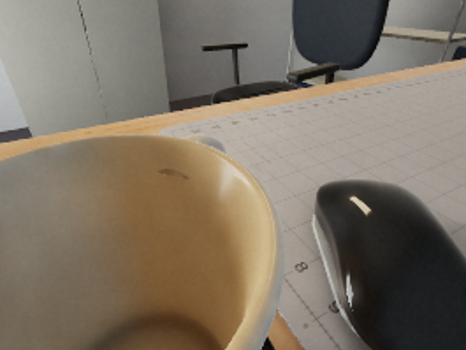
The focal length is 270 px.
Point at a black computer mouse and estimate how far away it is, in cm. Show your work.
Pixel: (394, 236)
Endpoints: (345, 320), (455, 242)
Size in pixels = √((455 - 345)² + (320 - 242)²) = 135 px
Physical size ≈ 6.4 cm
Depth = focal length · physical size / size in pixels = 270 · 6.4 / 135 = 12.8 cm
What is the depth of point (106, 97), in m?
1.81
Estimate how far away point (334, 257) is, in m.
0.14
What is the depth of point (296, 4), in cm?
138.0
